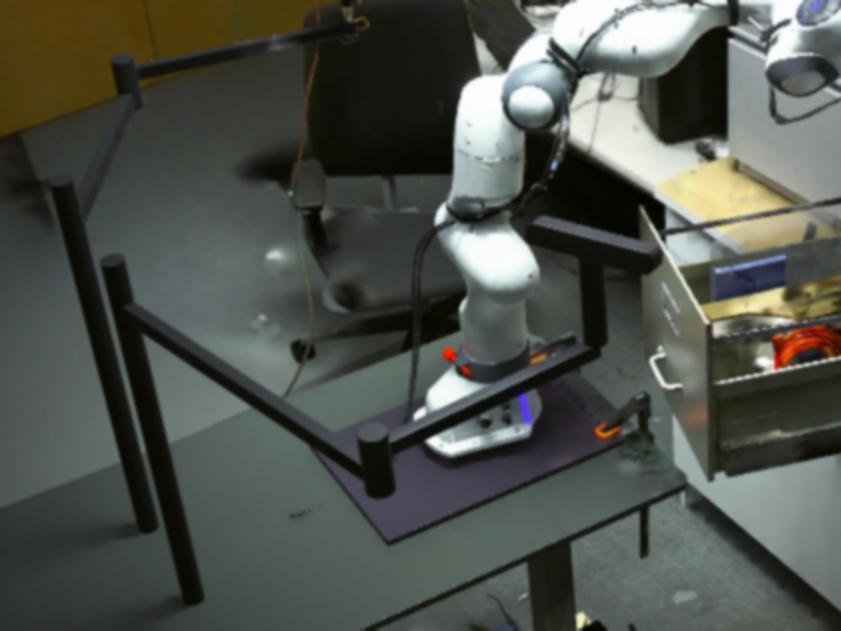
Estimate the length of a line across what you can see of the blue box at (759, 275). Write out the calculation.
Actual size ≈ 12.7 cm
Endpoints: (713, 285), (786, 270)
Apparent size = √((786 − 713)² + (285 − 270)²) = 75 px
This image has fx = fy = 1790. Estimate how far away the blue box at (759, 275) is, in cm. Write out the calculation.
Depth = focal length × actual size / apparent size = 1790 × 12.7 / 75 = 303.1 cm
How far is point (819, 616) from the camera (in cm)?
393.8
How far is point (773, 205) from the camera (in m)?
3.66
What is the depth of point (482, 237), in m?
2.87
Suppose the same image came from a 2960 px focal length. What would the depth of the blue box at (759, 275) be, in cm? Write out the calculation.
Depth = focal length × actual size / apparent size = 2960 × 12.7 / 75 = 501.2 cm
